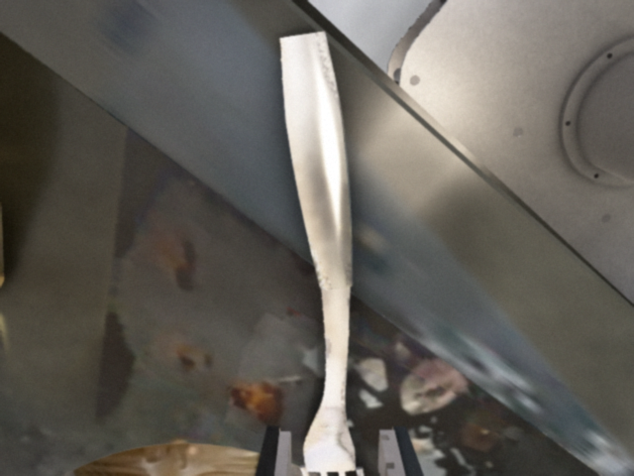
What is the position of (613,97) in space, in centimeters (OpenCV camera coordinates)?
(34.6, -16.3, 53.4)

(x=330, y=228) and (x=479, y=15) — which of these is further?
(x=479, y=15)

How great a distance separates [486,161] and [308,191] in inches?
22.62

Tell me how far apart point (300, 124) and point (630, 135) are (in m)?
0.521

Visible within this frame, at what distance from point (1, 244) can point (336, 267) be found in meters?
0.106

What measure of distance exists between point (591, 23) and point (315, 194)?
0.617 meters

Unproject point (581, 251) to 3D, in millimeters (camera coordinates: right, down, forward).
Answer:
(400, 20, 691)

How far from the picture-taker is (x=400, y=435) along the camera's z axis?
0.121 meters

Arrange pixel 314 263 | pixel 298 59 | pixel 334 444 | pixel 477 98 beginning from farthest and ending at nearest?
pixel 477 98 > pixel 334 444 > pixel 314 263 > pixel 298 59

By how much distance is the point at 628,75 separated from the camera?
20.81 inches

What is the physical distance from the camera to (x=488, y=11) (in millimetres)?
565

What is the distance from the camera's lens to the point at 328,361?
0.153 m

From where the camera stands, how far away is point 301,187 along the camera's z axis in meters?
0.124

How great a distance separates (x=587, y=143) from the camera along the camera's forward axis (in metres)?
0.589

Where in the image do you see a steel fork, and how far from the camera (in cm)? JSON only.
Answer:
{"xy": [307, 82], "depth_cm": 11.2}

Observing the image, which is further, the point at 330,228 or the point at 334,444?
the point at 334,444

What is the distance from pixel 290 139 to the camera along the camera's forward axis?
119 millimetres

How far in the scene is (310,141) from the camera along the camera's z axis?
0.387 feet
